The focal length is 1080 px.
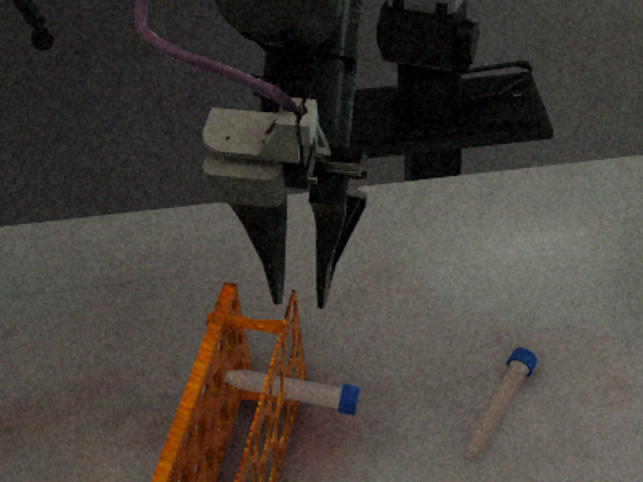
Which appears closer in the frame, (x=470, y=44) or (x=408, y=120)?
(x=470, y=44)

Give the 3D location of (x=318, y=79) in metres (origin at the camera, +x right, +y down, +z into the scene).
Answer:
(-0.002, -0.096, 0.638)

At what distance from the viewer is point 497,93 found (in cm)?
104.9

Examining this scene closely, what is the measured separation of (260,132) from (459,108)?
50.9 centimetres

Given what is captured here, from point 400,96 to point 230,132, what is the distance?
1.616ft

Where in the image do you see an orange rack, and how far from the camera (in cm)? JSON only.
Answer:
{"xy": [226, 319], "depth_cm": 78.1}

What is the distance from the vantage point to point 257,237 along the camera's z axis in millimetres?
671

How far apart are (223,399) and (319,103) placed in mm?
264

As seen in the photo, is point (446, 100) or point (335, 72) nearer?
point (335, 72)

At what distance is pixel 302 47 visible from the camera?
611mm

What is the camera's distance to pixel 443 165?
1096 millimetres

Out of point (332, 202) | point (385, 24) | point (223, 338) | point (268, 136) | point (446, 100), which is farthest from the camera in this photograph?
point (446, 100)

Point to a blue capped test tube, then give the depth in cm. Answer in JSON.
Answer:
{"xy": [507, 391], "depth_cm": 81.7}

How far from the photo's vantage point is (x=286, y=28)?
566mm

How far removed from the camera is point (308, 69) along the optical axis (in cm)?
63.7

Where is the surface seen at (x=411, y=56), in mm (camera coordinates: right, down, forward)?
(81, -167, 965)

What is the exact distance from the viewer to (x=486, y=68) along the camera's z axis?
1062mm

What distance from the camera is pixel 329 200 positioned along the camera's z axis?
0.61 meters

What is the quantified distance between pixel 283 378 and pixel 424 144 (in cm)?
34.9
